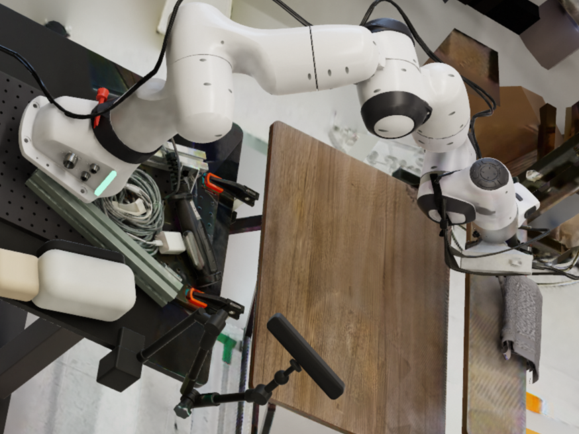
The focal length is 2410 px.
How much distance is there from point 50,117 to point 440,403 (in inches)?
39.33

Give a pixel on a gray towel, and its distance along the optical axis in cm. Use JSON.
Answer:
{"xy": [521, 318], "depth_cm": 466.1}

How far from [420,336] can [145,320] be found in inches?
25.96

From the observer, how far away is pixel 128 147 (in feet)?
13.630

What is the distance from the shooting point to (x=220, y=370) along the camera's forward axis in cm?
532.1

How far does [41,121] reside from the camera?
4202 mm

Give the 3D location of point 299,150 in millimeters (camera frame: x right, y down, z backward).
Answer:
(20, -131, -4737)

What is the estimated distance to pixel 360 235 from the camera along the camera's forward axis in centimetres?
473.2

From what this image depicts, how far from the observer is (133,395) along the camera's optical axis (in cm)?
514.0

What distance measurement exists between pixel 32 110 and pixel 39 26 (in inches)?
11.05

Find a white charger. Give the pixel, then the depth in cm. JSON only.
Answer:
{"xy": [169, 237], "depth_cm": 435.2}

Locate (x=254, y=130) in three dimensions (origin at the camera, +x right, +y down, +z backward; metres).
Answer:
(-0.083, -0.206, -5.737)

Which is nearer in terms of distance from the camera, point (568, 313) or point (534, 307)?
point (534, 307)

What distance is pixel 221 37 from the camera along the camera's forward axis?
4027 mm

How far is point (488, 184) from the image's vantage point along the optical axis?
4.349 metres

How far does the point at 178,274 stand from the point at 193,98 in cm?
49.8

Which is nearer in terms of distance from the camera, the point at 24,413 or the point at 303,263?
the point at 303,263

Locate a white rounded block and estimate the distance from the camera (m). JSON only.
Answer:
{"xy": [97, 287], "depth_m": 4.140}

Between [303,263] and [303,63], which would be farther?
[303,263]

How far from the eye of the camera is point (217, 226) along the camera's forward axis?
4499 millimetres
